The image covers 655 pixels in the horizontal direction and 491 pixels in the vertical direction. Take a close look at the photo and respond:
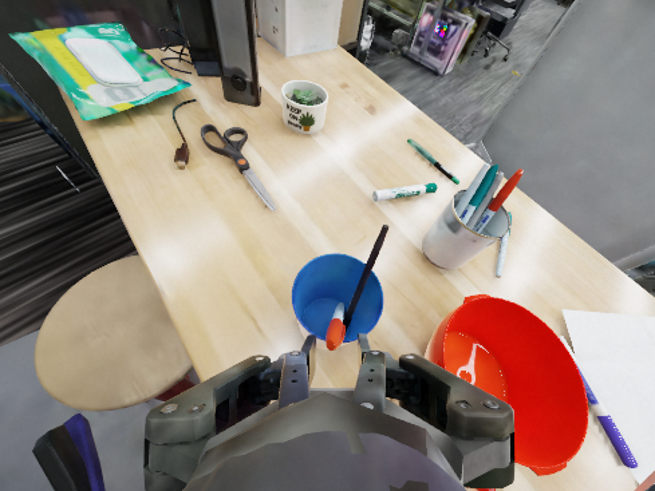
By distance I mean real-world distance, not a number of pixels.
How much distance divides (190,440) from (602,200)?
1.55 m

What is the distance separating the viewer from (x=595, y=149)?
104.2 centimetres

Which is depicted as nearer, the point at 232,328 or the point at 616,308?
the point at 232,328

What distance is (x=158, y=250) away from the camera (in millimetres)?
328

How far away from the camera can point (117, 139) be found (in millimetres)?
412

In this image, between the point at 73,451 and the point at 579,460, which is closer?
the point at 579,460

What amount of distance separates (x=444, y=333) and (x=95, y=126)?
22.30 inches

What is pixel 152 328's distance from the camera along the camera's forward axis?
0.58m

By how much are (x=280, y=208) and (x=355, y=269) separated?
0.18 meters

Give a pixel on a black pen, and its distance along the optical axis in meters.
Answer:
[358, 295], 0.249 meters

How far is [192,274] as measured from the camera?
317 mm

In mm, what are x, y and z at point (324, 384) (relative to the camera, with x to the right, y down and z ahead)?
(-1, 147, 272)

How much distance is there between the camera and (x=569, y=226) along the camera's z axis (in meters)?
1.14

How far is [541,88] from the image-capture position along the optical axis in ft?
4.31

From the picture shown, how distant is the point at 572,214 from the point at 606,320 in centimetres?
112.7

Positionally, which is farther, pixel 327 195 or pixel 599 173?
pixel 599 173

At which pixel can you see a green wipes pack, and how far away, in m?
(86, 54), 0.440 m

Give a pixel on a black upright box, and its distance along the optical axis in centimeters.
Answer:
(235, 46), 42.1 centimeters

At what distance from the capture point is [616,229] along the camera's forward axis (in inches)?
37.58

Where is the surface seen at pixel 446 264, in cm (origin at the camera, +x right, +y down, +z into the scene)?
(16.6, 2.5, 34.1)
